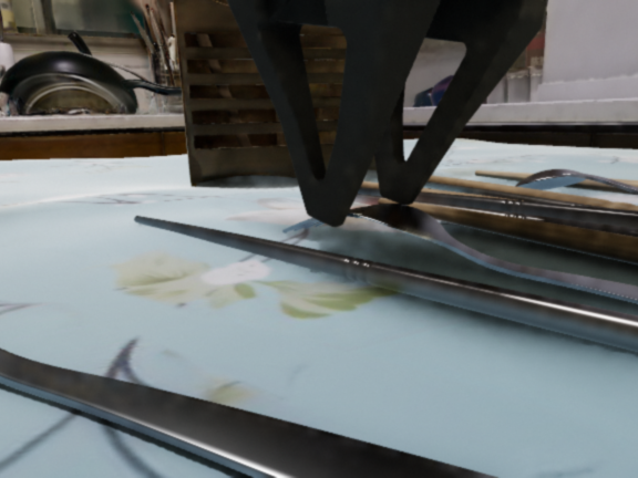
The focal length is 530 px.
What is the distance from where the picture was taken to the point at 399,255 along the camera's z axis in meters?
0.167

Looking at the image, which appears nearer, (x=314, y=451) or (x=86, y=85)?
(x=314, y=451)

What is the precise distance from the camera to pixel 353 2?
0.122m

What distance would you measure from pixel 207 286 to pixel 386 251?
60 millimetres

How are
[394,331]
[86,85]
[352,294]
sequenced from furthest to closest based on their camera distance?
[86,85]
[352,294]
[394,331]

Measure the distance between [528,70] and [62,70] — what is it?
3.644 feet

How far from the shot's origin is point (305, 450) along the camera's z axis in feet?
0.215

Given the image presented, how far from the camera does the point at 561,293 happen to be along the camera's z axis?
0.127m

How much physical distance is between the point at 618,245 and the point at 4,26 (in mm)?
1869

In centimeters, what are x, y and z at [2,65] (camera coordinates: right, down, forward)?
(-82.9, -45.5, 143.3)

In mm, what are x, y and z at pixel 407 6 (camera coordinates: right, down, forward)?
(20, -53, 120)

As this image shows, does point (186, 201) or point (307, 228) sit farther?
point (186, 201)

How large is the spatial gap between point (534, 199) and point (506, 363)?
16.2cm

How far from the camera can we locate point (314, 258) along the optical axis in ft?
0.491

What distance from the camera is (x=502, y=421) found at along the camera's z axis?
0.074 meters

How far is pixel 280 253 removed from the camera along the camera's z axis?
16.0cm

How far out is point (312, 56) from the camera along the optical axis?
1.161ft
